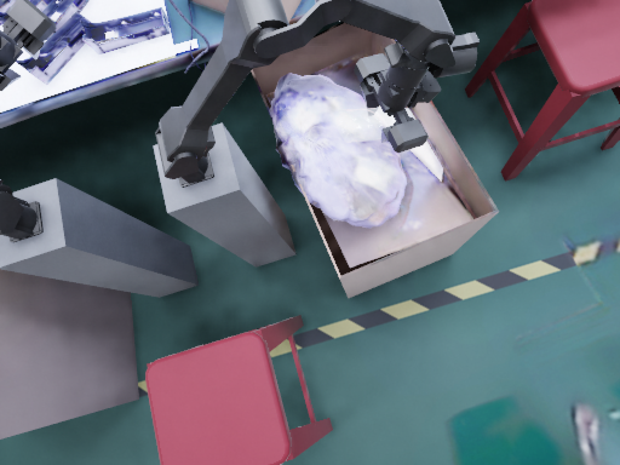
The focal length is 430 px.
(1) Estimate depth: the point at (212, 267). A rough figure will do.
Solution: 5 ft
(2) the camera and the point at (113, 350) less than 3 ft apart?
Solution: no
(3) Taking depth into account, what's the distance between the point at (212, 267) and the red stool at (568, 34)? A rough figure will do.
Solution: 4 ft
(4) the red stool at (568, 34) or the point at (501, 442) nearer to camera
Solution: the red stool at (568, 34)
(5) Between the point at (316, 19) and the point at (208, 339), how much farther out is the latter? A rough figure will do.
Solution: 3 ft
